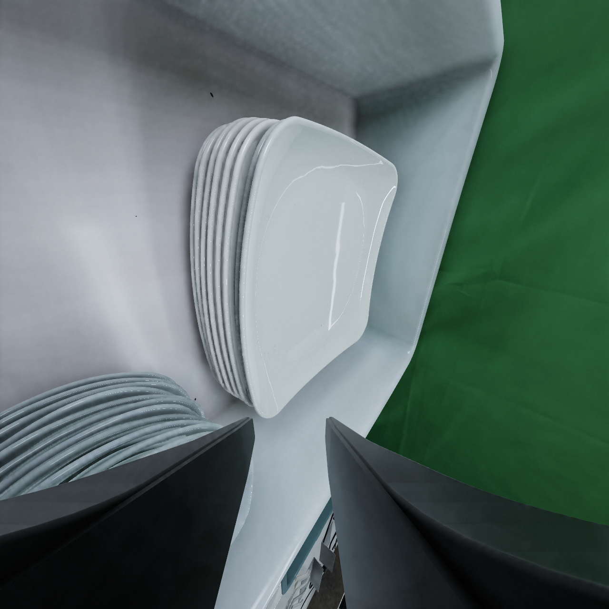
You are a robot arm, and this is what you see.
Measured from the camera, the spot at pixel [251, 296] is 17.8 cm away.
From the viewpoint of this photo, the white plate at [315, 180] is 19.9 cm away.
Between the spot at pixel [106, 378] and the spot at pixel [69, 412], the one more in the foreground is the spot at pixel [69, 412].
Looking through the camera, the spot at pixel [166, 216] is about 17.7 cm away.
In camera coordinates, the spot at pixel [122, 4] has a depth of 12.8 cm.
